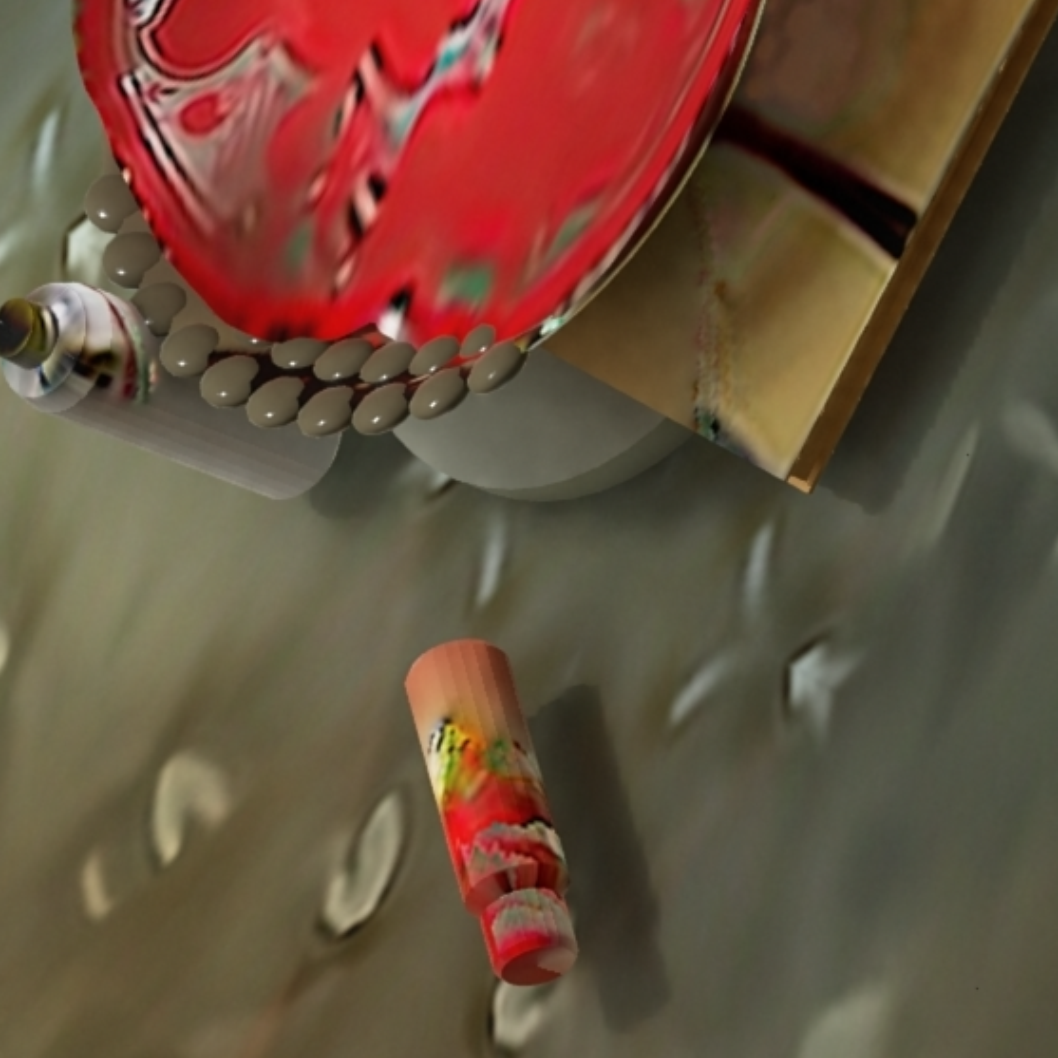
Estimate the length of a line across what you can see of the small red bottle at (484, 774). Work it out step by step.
True span: about 3.7 cm
Edges: (433, 788), (537, 760)
Span in pixels = sqrt((537 - 433)^2 + (788 - 760)^2) = 108 px
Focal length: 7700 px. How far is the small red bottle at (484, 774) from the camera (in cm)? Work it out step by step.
Depth = focal length * true span / span in pixels = 7700 * 3.7 / 108 = 263.8 cm
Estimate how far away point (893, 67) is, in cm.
262.7
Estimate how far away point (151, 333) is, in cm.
272.3
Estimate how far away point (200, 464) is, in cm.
276.4
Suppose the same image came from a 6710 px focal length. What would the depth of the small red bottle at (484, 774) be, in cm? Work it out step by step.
Depth = focal length * true span / span in pixels = 6710 * 3.7 / 108 = 229.9 cm
